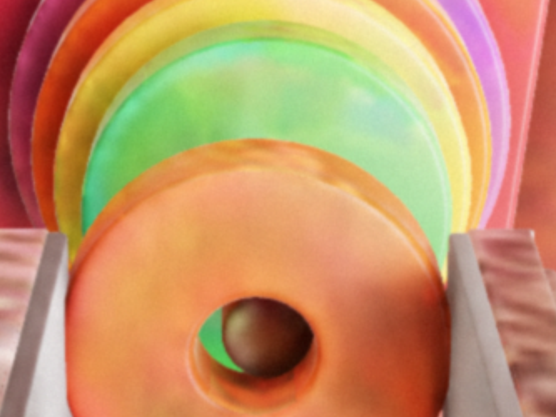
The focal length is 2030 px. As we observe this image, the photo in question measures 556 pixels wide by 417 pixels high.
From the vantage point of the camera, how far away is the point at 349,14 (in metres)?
0.188

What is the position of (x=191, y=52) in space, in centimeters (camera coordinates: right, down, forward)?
(-0.8, -1.4, 18.1)

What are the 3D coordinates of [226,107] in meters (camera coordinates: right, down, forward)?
(-0.005, -0.009, 0.182)

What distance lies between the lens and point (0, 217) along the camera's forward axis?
0.220 m

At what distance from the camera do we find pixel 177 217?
0.494 feet

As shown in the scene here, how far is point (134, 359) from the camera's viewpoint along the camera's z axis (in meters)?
0.155

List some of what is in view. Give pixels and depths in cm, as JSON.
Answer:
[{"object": "orange hanoi block", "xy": [308, 207], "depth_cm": 15.1}]

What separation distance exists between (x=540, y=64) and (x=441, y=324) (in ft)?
0.255

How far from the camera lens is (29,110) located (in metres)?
0.207

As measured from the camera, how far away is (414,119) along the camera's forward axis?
0.598ft

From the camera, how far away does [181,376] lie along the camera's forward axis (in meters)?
0.155

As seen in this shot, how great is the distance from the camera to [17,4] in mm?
212
